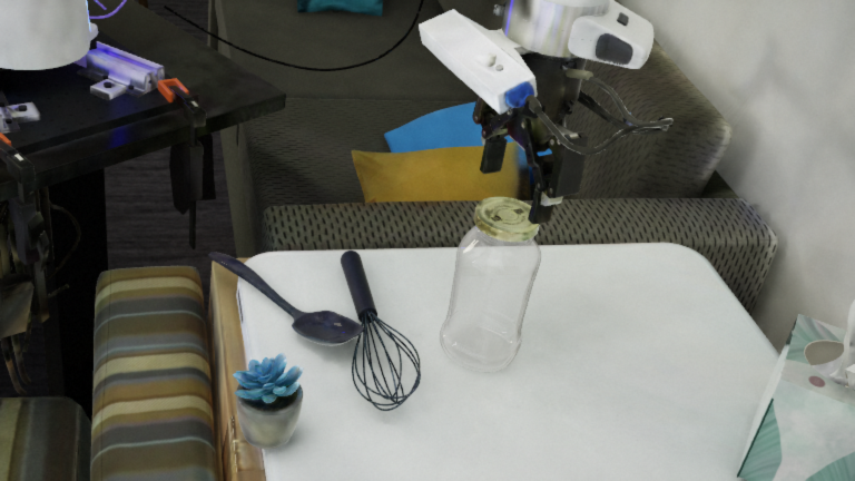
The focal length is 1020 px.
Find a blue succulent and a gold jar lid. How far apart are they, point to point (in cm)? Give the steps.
Blue succulent: at (278, 393), depth: about 91.1 cm
Gold jar lid: at (513, 225), depth: about 100.1 cm
Gap across the image: about 26.4 cm
Depth gap = 100.1 - 91.1 = 9.0 cm
Total distance = sqrt(gap across the image^2 + depth gap^2) = sqrt(26.4^2 + 9.0^2) = 27.9 cm
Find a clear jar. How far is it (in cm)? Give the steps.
Position in the image: (477, 332)
Edges: (450, 292), (526, 308)
Apparent size = sqrt((526 - 450)^2 + (308 - 292)^2) = 78 px
Real size: about 7.9 cm
Distance from the camera = focal length * real size / apparent size = 1020 * 7.9 / 78 = 103.3 cm
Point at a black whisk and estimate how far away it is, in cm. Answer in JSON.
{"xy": [363, 301], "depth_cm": 110.8}
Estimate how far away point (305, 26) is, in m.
2.326
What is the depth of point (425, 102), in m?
2.082
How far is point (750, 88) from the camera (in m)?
1.598
